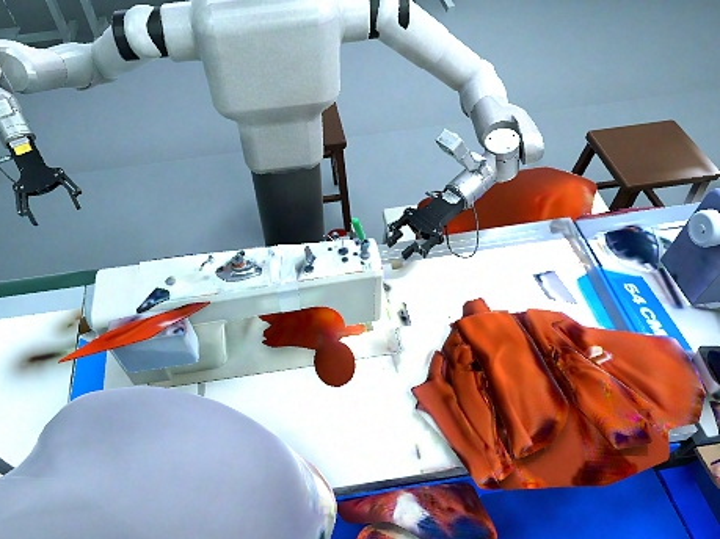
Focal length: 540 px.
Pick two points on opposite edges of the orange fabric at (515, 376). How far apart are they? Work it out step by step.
Actual size ~ 11.5 cm
Edge pixels: (489, 389), (545, 363)
Size in the image = sqrt((545 - 489)**2 + (389 - 363)**2) = 62 px
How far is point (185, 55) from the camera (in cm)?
100.2
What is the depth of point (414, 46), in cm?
105.8
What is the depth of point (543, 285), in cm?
114.4
